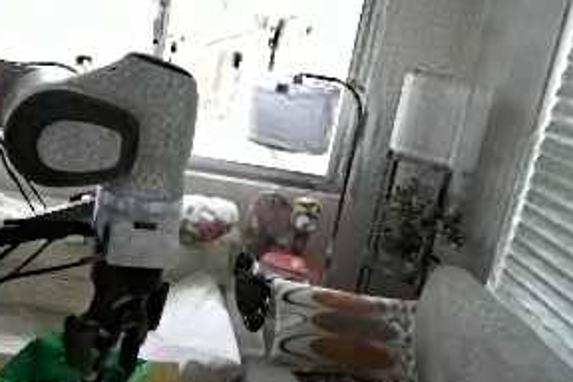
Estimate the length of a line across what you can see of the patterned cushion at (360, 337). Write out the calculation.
Real size ≈ 43.2 cm
Edge pixels: (276, 323), (413, 346)
Apparent size = √((413 - 276)² + (346 - 323)²) = 139 px
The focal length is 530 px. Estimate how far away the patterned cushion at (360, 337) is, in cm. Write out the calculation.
Depth = focal length · real size / apparent size = 530 · 43.2 / 139 = 164.7 cm
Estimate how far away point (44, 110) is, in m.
0.43
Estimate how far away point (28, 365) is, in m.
0.66
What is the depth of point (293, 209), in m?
2.28
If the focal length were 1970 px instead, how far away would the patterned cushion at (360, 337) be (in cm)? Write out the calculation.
Depth = focal length · real size / apparent size = 1970 · 43.2 / 139 = 612.3 cm
